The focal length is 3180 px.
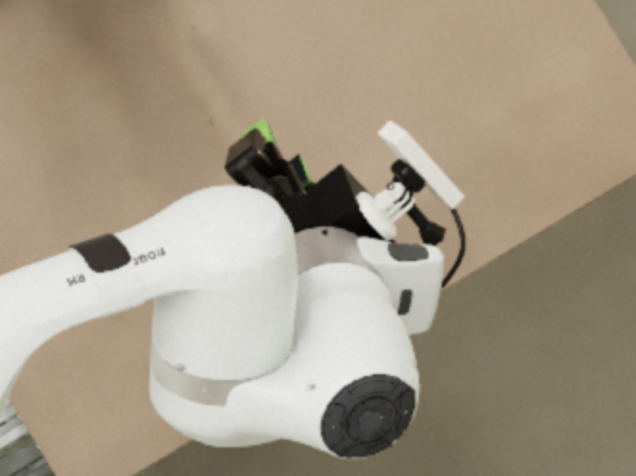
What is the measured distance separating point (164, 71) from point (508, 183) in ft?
1.002

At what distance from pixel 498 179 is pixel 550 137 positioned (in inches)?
2.25

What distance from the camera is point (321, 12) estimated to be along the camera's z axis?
270.1cm

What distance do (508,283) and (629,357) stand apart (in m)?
0.160

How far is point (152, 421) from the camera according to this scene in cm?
266.0

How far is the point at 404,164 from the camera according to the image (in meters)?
2.278

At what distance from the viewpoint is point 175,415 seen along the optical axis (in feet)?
7.076

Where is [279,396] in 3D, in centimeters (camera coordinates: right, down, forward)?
(-2.6, 10.6, 213.1)

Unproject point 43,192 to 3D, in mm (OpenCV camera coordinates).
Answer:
(-231, -38, 2679)

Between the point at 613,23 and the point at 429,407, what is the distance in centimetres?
48.6

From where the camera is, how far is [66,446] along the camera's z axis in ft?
8.716

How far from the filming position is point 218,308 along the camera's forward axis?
2.098 meters

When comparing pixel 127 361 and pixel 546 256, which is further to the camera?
pixel 546 256

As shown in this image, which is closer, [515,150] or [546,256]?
[515,150]

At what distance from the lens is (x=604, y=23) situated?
270.5 centimetres

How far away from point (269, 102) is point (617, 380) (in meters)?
0.998

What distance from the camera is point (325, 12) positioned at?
2.701 m

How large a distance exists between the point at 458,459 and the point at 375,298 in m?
1.394

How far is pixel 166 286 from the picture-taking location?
2.083 metres

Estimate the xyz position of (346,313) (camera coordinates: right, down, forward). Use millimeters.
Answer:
(20, 52, 2161)
